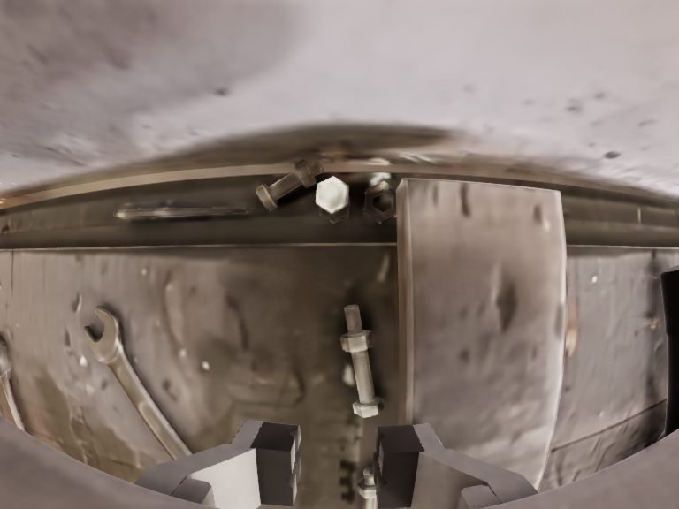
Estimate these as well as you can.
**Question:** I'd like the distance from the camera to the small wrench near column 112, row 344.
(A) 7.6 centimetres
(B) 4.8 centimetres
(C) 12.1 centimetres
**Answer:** (C)

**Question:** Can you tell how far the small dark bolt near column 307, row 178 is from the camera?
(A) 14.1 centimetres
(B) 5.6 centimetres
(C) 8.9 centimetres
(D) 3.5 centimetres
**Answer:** (A)

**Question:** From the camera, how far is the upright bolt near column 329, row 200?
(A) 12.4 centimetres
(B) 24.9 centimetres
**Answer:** (A)

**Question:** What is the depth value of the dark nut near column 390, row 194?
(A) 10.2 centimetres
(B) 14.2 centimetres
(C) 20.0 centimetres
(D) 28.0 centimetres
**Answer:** (B)

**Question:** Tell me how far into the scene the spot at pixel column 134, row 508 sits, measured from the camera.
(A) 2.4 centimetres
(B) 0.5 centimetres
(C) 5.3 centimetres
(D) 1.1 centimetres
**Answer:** (A)

